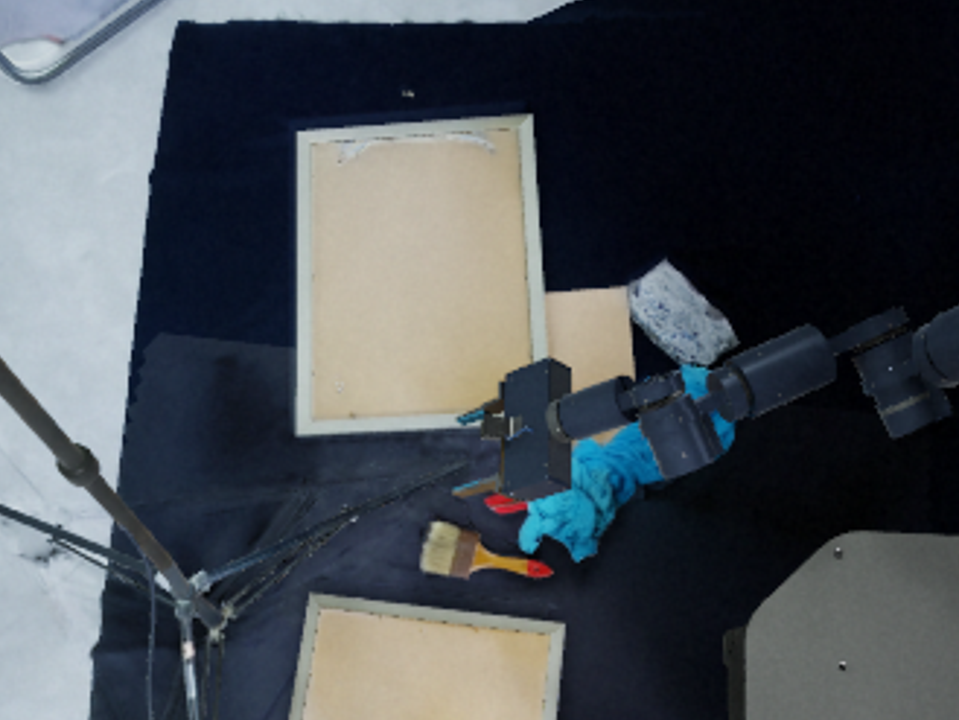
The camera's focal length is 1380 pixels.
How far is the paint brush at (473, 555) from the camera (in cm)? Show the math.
Physical span ≈ 20.1 cm
Edge pixels: (423, 543), (550, 575)
Span in the image = √((550 − 423)² + (575 − 543)²) = 131 px
Distance from the camera = focal length × physical span ÷ span in the image = 1380 × 20.1 ÷ 131 = 211.7 cm
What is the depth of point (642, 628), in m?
2.079
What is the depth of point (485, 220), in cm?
231.3
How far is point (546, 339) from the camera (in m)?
2.229
